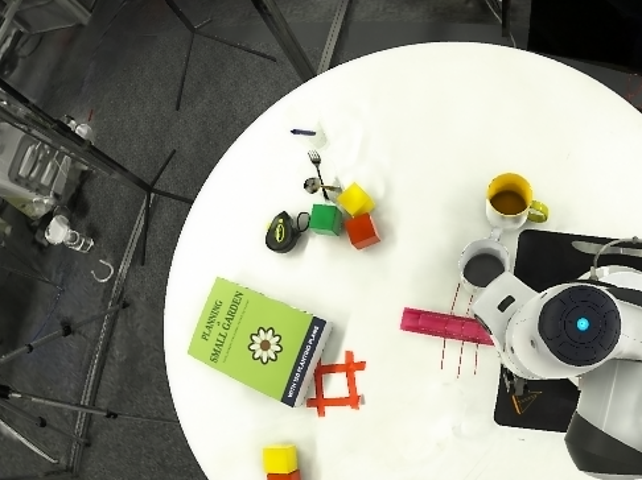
Q1. Find the depth of the green book near (285,356). Answer in a sentence.
A1. That's 90.0 centimeters.

Q2. More than 100 centimeters between the camera and the pink roll near (459,329)? True or false?
A2. False

Q3. How much greater is the camera distance to the surface at (266,143) than to the surface at (593,244)? Answer in a sentence.
A3. It's 28.0 centimeters deeper.

Q4. The red tape strips near (346,368) are how far from the camera? Tell me briefly.
A4. Approximately 90.5 centimeters.

Q5. I want to know how far the black tape measure near (288,238) is from the camera. Tell me briefly.
A5. Estimated at 97.1 centimeters.

Q6. From where this photo was taken, how far away is the surface at (614,153)? Tell me briefly.
A6. Maybe 83.7 centimeters.

Q7. If you stretched a string from the pink roll near (459,329) straight to the surface at (266,143), how long would it be? Tell me briefly.
A7. Around 59.0 centimeters.

Q8. What's the z-distance of the surface at (205,355) from the camera? Tell me briefly.
A8. About 95.3 centimeters from the camera.

